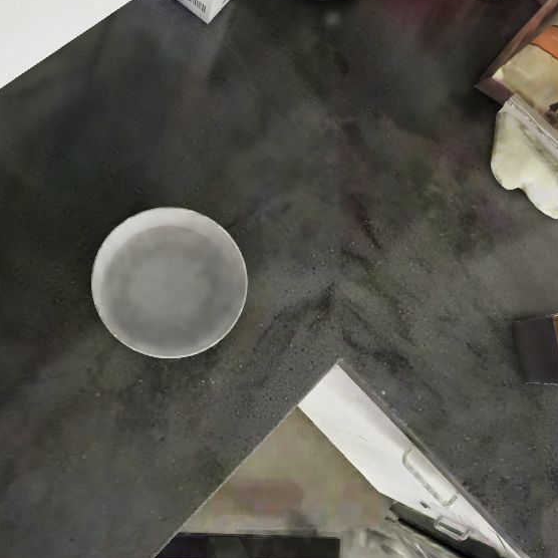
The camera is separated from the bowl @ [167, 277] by 0.716 m.
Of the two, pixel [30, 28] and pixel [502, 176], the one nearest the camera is pixel [30, 28].
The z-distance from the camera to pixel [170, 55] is 0.766 m.
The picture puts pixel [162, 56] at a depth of 0.763 m.
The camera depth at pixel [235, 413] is 0.711 m.
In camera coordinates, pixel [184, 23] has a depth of 0.777 m.
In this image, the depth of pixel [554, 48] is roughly 0.723 m.
